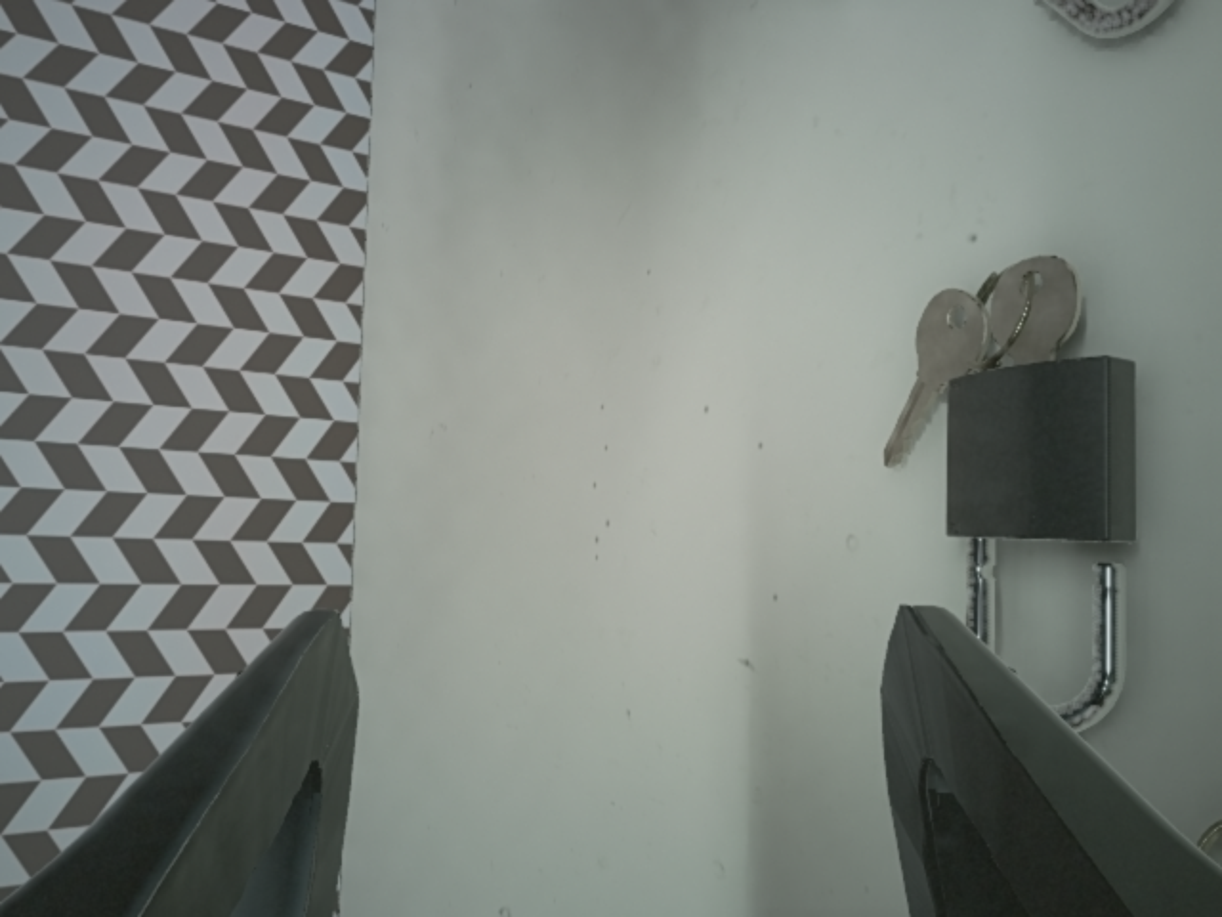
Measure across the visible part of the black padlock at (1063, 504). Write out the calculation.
Actual size ≈ 3.1 cm
Opposite edges: (947, 504), (1136, 504)
Size in the image = 1136 − 947 = 189 px
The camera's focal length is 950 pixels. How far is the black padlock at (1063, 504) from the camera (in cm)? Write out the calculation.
Distance = focal length × actual size ÷ size in the image = 950 × 3.1 ÷ 189 = 15.6 cm
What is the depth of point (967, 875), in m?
0.086
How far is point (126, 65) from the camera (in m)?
0.555
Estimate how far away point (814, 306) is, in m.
0.223
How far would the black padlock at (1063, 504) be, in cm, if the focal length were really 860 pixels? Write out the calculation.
Distance = focal length × actual size ÷ size in the image = 860 × 3.1 ÷ 189 = 14.1 cm
